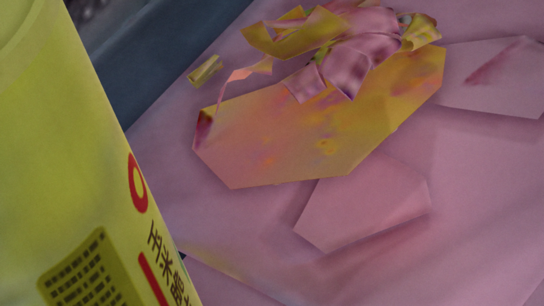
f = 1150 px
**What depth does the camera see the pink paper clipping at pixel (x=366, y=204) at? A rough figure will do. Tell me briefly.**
The pink paper clipping at pixel (x=366, y=204) sits about 45cm away.

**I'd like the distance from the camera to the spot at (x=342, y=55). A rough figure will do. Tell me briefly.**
45cm.

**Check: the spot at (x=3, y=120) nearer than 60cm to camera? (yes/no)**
Yes

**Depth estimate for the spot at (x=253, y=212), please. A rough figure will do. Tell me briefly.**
I'd estimate 47cm.

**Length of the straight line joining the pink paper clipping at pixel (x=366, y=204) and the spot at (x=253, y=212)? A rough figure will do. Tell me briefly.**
It comes to 5cm.

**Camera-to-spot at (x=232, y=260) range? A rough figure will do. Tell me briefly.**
Roughly 45cm.

